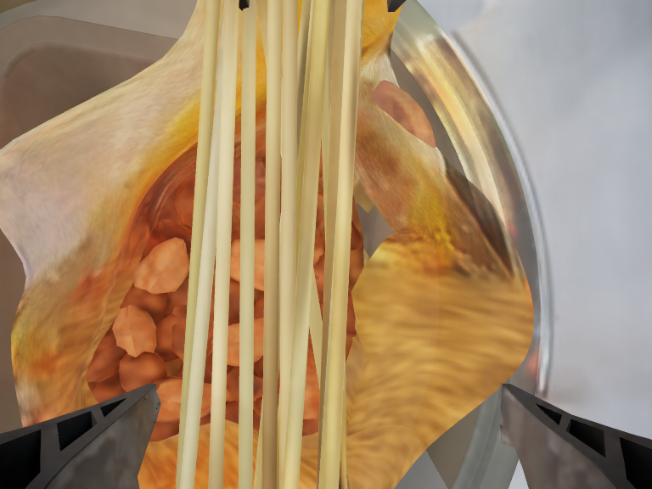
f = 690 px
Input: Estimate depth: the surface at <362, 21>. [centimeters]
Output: In camera coordinates, the surface at <362, 21> has a depth of 13.7 centimeters.
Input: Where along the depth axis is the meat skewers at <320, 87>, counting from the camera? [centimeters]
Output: Seen from the camera, the meat skewers at <320, 87> lies at a depth of 12.7 centimeters.
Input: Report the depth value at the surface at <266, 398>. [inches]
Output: The surface at <266, 398> lies at roughly 5.2 inches from the camera.
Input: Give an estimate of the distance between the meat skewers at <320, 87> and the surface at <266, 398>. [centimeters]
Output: Straight-line distance, the meat skewers at <320, 87> to the surface at <266, 398>: 5.9 centimeters.
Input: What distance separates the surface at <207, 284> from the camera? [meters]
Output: Seen from the camera, the surface at <207, 284> lies at a depth of 0.138 meters.
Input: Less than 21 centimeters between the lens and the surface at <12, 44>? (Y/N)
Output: N
